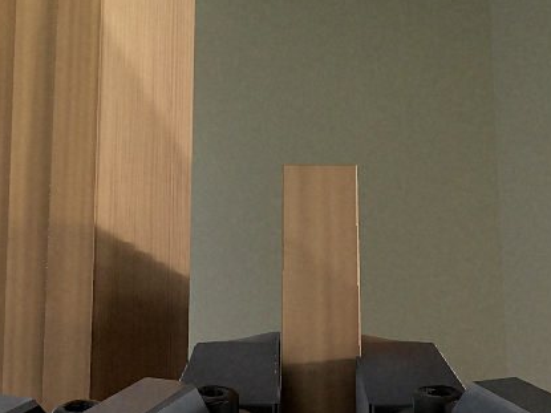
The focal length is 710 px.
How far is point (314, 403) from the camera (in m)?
0.10
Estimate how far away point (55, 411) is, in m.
0.07
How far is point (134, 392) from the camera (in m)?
0.06
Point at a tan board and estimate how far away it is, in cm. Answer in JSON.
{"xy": [333, 206], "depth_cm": 10.5}
